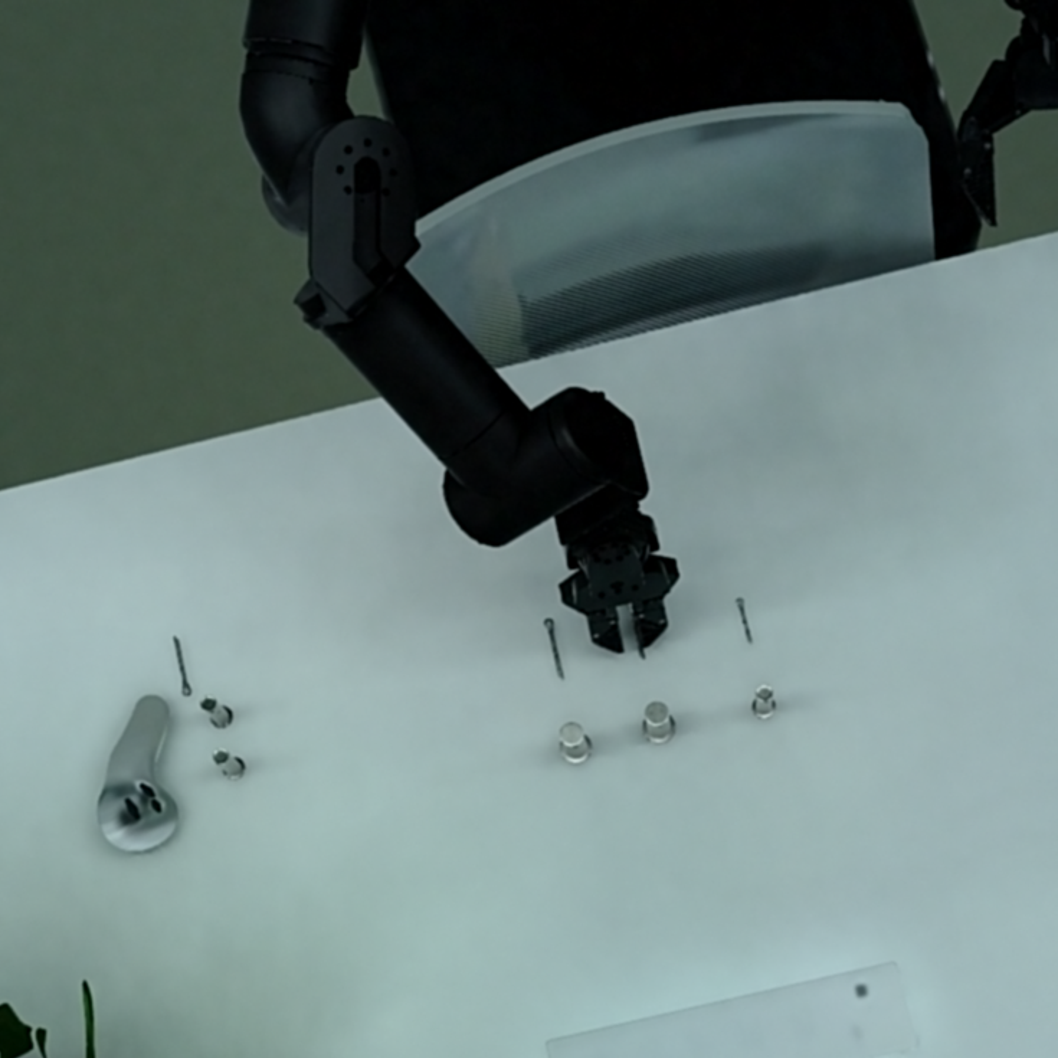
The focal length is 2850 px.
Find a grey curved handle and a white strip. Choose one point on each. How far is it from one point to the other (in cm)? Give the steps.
Grey curved handle: pixel (137, 821), depth ≈ 236.4 cm
White strip: pixel (851, 1025), depth ≈ 229.2 cm
Difference across the image ≈ 60.2 cm
Depth difference = 236.4 - 229.2 = 7.2 cm
Total distance = sqrt(difference across the image^2 + depth difference^2) = sqrt(60.2^2 + 7.2^2) = 60.6 cm
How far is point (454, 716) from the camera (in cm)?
239.4
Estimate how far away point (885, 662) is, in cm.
236.3
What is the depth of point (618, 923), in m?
2.337
